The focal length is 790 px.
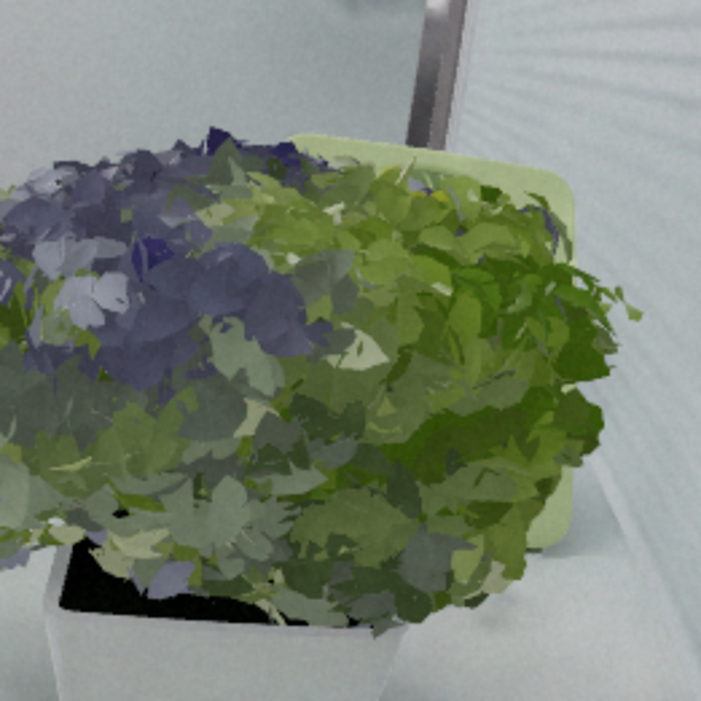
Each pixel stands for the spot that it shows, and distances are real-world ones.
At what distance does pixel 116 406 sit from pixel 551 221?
101 mm

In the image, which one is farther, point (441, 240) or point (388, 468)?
point (441, 240)

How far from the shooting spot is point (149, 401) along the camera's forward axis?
131mm

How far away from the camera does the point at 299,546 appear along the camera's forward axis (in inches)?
6.07

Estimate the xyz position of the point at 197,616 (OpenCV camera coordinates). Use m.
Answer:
(-0.031, 0.055, 0.154)

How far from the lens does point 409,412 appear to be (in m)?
0.135

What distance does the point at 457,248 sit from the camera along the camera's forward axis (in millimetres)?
159

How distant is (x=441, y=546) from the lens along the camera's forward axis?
14.7cm

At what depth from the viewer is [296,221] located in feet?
0.503

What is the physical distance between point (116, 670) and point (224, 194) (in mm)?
100

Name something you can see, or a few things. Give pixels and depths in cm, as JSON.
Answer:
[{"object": "potted purple flowers", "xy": [256, 347], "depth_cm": 12.6}]

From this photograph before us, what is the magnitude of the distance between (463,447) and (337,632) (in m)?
0.047

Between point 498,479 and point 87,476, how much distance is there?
0.075m

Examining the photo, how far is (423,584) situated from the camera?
0.148 m

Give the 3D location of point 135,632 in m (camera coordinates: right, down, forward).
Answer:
(-0.042, 0.056, 0.145)

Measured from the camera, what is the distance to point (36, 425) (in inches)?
5.14
